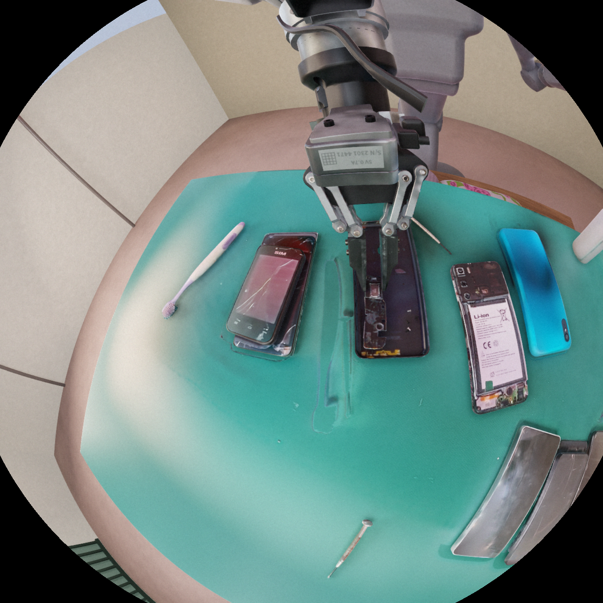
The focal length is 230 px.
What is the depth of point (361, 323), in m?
0.240
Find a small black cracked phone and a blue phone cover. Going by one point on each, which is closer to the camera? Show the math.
Small black cracked phone: at (264, 297), depth ≈ 25.4 cm
Blue phone cover: at (541, 288), depth ≈ 17.5 cm
Depths: 17.5 < 25.4
Closer: blue phone cover
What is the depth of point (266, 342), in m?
0.234
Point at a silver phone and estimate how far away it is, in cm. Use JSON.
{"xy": [523, 437], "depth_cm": 13.1}
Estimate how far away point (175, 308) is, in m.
0.317
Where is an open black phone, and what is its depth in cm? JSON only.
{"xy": [504, 382], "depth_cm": 16.3}
